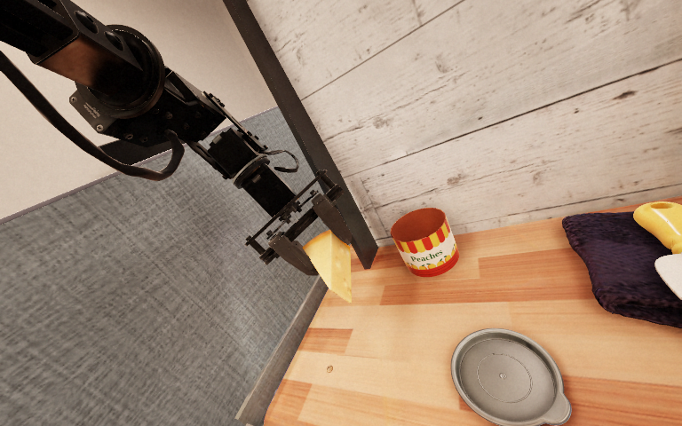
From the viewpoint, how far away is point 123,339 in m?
0.200

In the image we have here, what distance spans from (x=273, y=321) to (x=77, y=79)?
278 mm

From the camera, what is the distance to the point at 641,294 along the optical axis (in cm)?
16.5

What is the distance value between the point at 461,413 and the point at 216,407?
0.697ft

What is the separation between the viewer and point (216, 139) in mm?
212

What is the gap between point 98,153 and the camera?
115 mm

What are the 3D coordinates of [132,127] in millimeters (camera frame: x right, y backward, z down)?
(-130, -159, -54)

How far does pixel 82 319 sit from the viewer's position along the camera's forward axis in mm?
185

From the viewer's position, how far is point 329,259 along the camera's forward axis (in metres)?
0.216

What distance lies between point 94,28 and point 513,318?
31.4cm

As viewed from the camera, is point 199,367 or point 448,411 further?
point 199,367

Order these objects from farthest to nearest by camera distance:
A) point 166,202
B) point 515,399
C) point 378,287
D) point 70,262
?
point 378,287
point 166,202
point 70,262
point 515,399

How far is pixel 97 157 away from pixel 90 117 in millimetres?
60

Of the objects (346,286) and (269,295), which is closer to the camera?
(346,286)

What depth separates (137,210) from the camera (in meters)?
0.231

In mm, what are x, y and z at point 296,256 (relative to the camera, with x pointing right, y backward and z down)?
(-40, -226, 39)

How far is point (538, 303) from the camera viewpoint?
207 mm
